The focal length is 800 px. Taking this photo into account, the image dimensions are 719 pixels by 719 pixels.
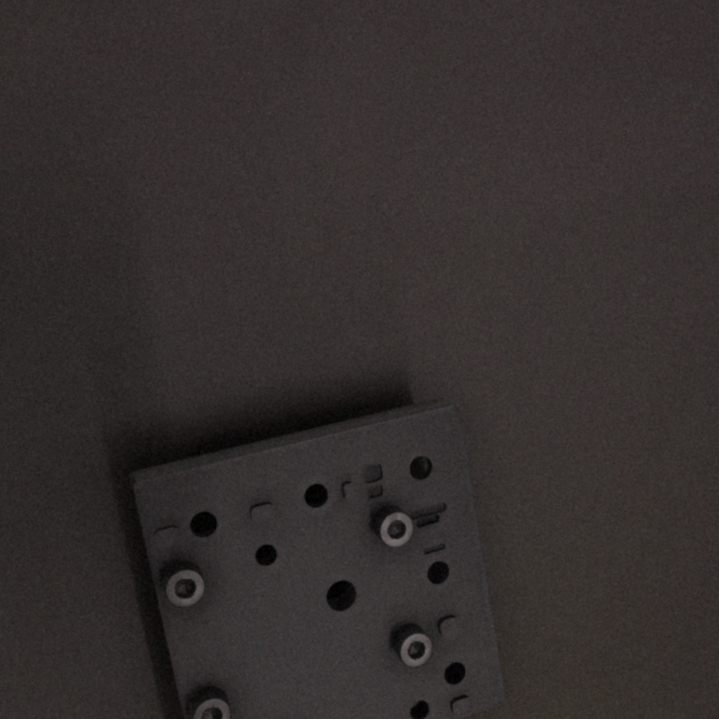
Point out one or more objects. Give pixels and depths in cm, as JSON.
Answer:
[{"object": "grey metal mounting plate", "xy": [430, 632], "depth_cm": 29.6}]

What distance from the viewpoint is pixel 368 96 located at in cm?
31.2

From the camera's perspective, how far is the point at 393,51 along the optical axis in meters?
0.313

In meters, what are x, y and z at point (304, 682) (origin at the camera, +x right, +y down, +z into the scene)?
(-0.019, 0.114, 0.283)

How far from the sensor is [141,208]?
29.0 centimetres

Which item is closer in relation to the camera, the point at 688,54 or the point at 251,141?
the point at 251,141

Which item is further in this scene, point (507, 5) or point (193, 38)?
point (507, 5)

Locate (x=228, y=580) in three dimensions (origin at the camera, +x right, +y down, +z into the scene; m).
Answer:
(-0.044, 0.075, 0.272)

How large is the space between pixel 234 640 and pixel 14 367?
0.402 ft

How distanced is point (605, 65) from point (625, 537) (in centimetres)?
21.0

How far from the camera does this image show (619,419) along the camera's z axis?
0.360m

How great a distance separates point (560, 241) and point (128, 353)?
0.606ft

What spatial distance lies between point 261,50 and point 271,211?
2.36 inches

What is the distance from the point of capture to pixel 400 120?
31.6 centimetres

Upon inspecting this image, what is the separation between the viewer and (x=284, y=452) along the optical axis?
0.897ft

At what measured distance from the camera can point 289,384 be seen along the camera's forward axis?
1.027 ft

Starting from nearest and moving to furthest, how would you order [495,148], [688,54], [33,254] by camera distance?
[33,254] < [495,148] < [688,54]

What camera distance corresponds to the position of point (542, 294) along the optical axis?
13.48 inches
